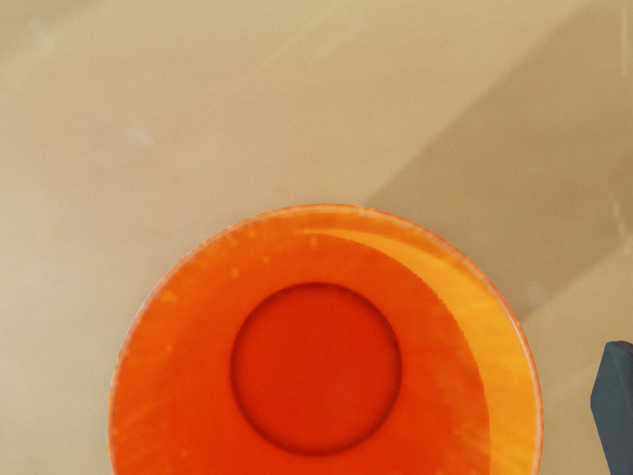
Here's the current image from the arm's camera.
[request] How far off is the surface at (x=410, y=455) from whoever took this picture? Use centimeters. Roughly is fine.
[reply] 17cm.
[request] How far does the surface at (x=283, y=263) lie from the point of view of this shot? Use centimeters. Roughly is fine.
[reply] 16cm.
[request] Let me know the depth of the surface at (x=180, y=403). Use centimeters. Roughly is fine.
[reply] 15cm.
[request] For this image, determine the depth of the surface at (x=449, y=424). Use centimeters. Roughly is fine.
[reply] 16cm.
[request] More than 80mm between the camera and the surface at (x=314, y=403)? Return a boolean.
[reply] True
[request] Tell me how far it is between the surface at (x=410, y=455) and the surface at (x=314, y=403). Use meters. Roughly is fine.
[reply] 0.04m.
